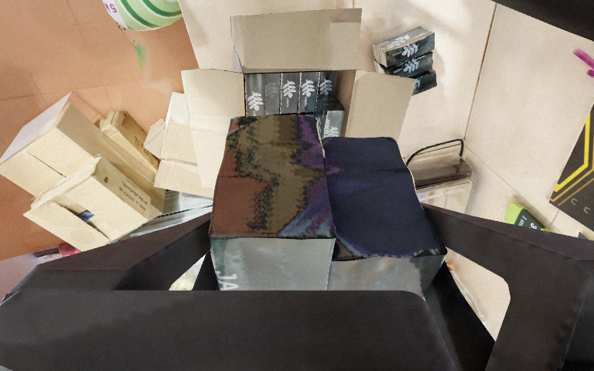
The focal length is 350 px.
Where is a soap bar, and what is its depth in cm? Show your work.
Pixel: (292, 205)
Opposite edges: (212, 202), (330, 202)
Size in the image = 330 - 212 = 118 px
Physical size ≈ 3.5 cm
Depth = focal length · physical size / size in the image = 350 · 3.5 / 118 = 10.4 cm
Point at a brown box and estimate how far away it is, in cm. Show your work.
Pixel: (83, 200)
Opposite edges: (63, 240), (119, 175)
Size in the image = √((119 - 63)² + (240 - 175)²) = 86 px
Physical size ≈ 34.6 cm
Depth = focal length · physical size / size in the image = 350 · 34.6 / 86 = 140.8 cm
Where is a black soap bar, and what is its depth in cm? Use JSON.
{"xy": [409, 48], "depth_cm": 67.2}
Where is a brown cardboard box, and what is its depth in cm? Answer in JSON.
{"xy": [207, 97], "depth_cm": 56.9}
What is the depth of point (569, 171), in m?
0.648
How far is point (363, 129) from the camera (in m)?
0.644
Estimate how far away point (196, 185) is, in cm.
161.9
